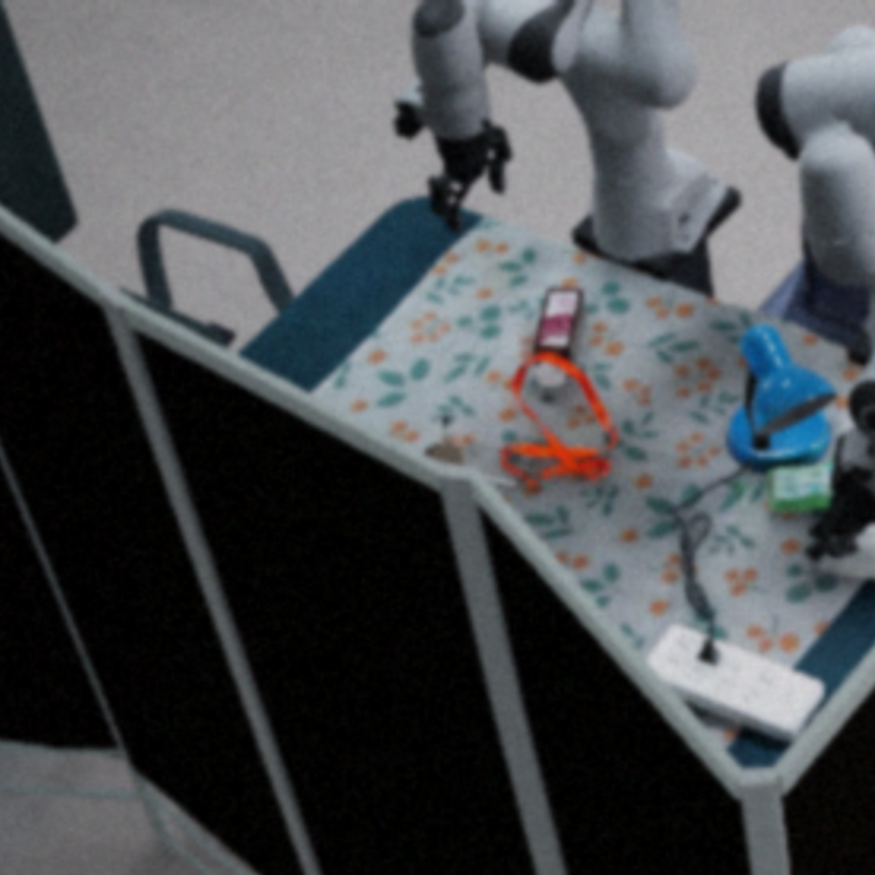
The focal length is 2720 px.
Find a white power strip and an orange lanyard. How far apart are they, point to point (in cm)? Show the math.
White power strip: pixel (692, 680), depth ≈ 349.7 cm
Orange lanyard: pixel (534, 448), depth ≈ 383.1 cm
Gap across the image ≈ 38.3 cm
Depth gap = 383.1 - 349.7 = 33.4 cm
Distance = √(gap across the image² + depth gap²) = √(38.3² + 33.4²) = 50.8 cm
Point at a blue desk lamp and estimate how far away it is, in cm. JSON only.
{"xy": [790, 435], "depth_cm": 378.1}
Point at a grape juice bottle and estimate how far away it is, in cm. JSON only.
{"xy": [572, 318], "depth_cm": 393.0}
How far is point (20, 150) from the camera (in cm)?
436.7
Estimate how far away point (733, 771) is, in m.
2.471
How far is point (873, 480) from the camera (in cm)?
350.3
